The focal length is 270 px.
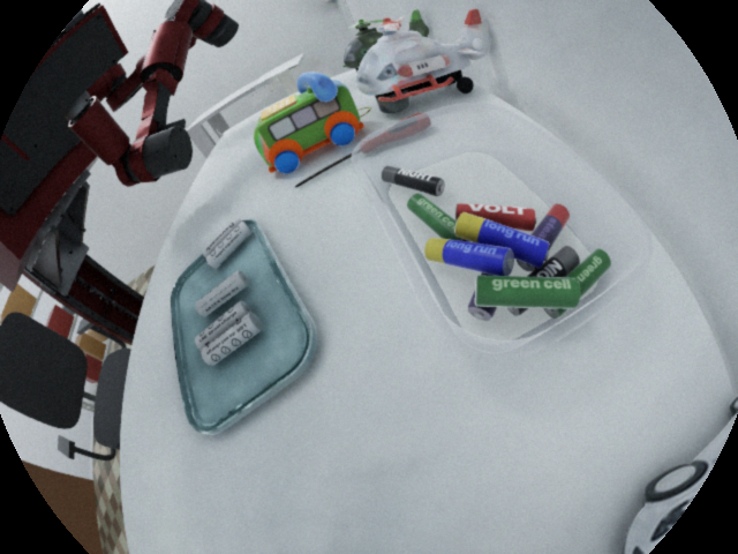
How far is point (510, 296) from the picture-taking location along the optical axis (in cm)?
10.4

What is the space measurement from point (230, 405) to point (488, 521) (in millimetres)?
158

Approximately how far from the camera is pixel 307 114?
23.8cm

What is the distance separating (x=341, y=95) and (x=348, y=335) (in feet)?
0.765

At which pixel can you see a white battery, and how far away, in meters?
[216,297], 0.184 meters

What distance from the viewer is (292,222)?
0.731 ft

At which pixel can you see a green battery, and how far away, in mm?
(506,290), 105 mm

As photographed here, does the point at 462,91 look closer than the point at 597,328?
No

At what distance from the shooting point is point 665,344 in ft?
0.262

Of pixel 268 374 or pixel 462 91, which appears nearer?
pixel 268 374

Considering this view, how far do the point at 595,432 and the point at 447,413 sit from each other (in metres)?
0.076

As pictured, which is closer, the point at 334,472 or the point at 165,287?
the point at 334,472

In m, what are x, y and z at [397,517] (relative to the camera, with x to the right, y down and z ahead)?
(0.013, 0.110, 0.089)

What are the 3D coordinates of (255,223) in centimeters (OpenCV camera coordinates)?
(-10.3, -4.9, 22.8)

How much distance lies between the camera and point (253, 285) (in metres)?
0.194

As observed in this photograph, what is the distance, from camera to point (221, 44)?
0.330 meters

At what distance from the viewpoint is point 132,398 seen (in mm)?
177

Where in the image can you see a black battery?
(392,172)

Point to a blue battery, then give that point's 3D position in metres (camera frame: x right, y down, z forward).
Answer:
[489,231], at (0.059, -0.022, 0.123)

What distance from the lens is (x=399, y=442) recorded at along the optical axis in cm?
11.0

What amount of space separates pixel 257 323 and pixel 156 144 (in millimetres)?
271
